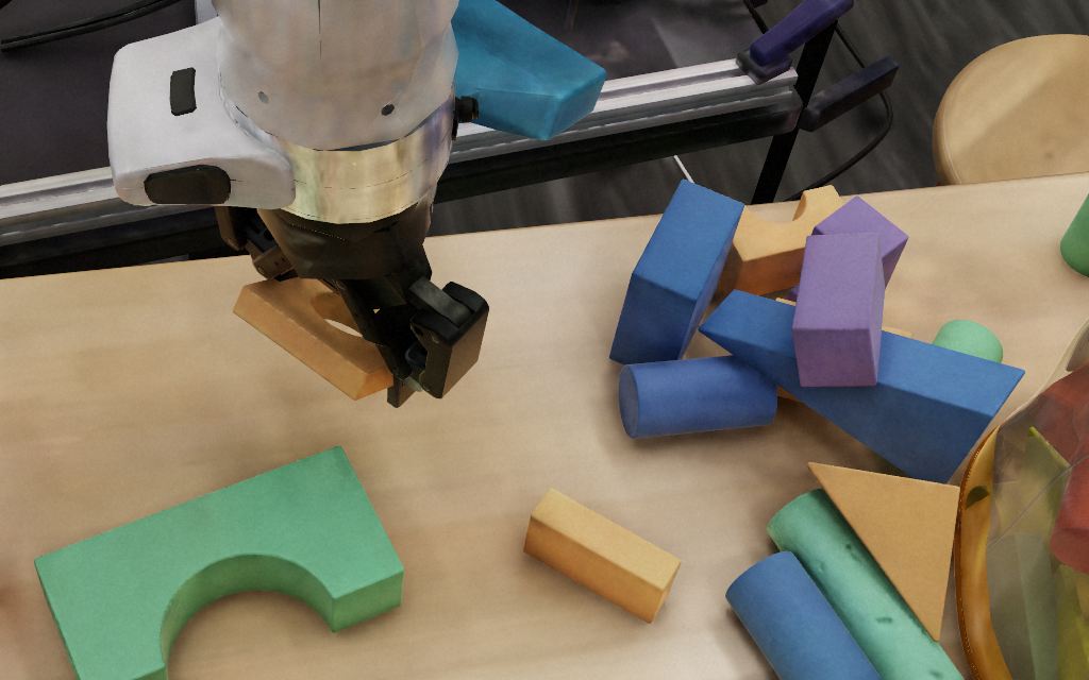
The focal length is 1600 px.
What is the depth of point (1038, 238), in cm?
96.2
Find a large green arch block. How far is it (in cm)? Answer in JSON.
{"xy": [119, 583], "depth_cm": 72.1}
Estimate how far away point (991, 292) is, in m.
0.93
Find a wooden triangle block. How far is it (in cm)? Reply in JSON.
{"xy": [884, 511], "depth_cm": 76.6}
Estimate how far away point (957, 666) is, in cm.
78.9
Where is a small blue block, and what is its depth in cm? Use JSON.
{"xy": [707, 385], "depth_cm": 82.2}
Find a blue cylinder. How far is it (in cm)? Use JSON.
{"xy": [805, 617], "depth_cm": 75.0}
